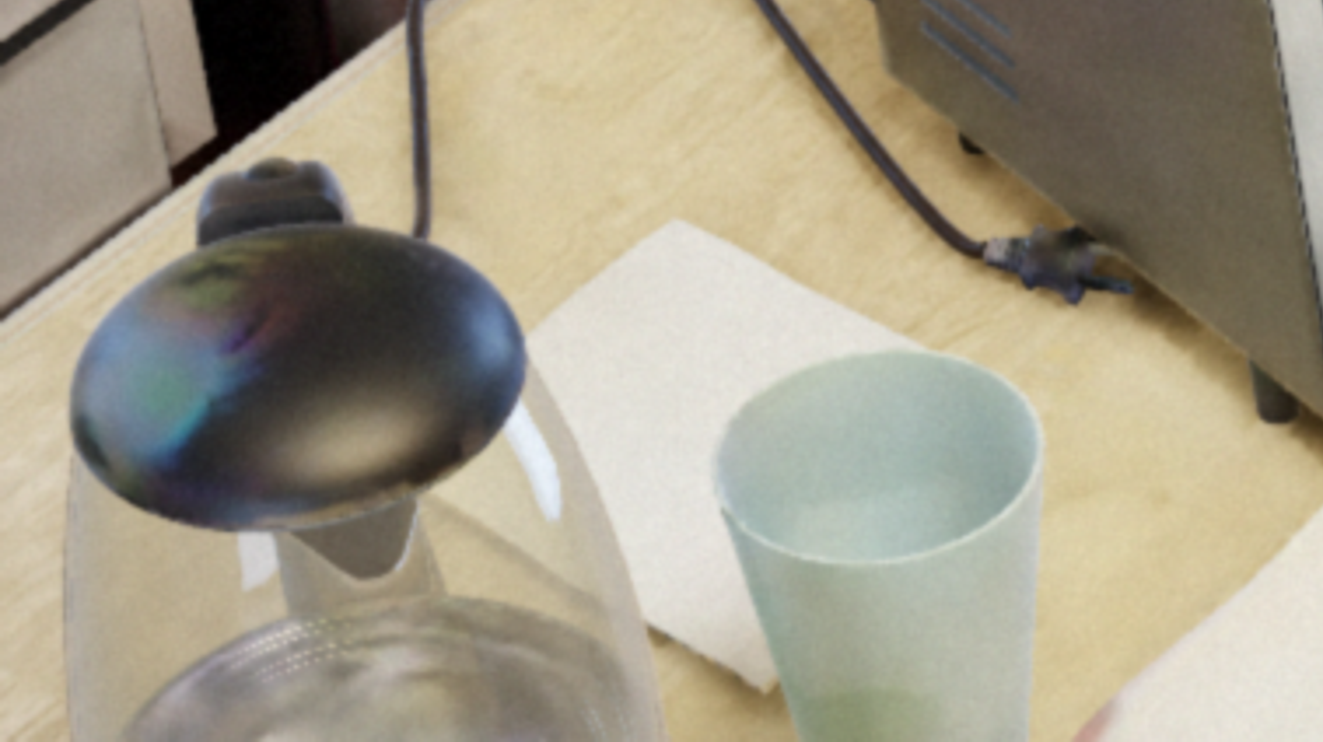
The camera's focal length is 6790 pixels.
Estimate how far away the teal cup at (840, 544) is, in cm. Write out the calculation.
Actual size: about 8.2 cm
Opposite edges: (732, 544), (1039, 544)
Size in the image = 1039 - 732 = 307 px
Distance = focal length * actual size / size in the image = 6790 * 8.2 / 307 = 181.4 cm
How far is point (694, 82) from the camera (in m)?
2.160
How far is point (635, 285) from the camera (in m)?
2.069
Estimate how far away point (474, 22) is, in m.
2.194
